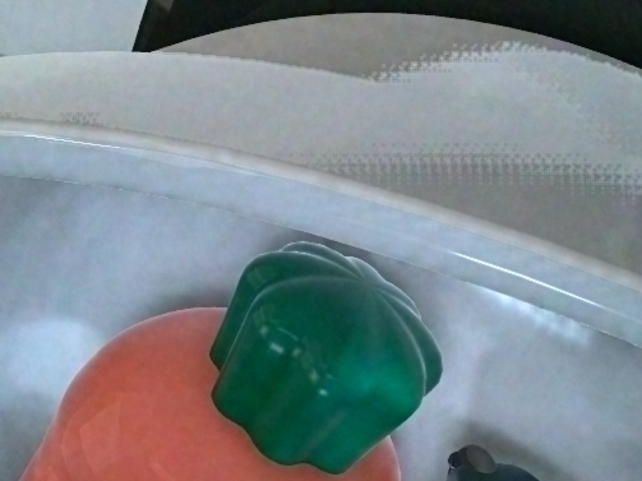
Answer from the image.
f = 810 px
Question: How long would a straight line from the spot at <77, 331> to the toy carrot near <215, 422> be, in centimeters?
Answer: 4

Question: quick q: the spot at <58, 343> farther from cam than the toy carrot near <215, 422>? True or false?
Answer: true

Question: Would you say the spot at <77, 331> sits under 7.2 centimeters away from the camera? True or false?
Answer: false

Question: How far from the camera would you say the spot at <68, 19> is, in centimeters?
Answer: 9

